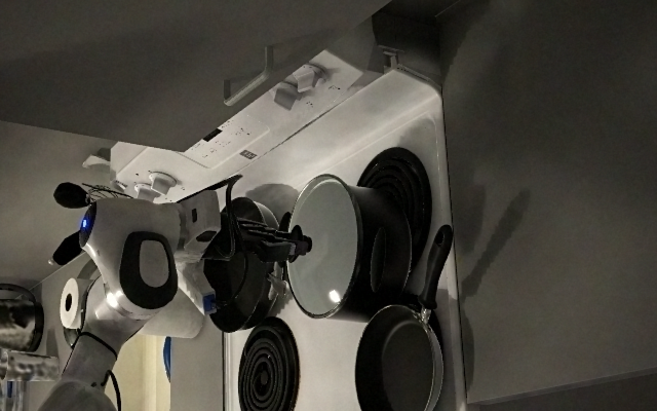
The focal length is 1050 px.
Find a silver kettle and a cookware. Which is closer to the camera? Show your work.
Silver kettle: pixel (27, 337), depth ~ 320.0 cm
Cookware: pixel (331, 235), depth ~ 164.3 cm
Depths: 164.3 < 320.0
Closer: cookware
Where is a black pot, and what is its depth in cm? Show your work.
Position in the image: (389, 261)
Edges: (338, 320), (393, 197)
Size in the image = sqrt((393 - 338)**2 + (320 - 197)**2) = 135 px
Real size ~ 21.7 cm
Depth = focal length * real size / size in the image = 1050 * 21.7 / 135 = 168.8 cm
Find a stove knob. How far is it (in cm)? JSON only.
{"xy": [316, 76], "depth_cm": 162.3}
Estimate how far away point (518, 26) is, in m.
1.552
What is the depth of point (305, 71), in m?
1.626
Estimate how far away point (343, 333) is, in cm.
184.4
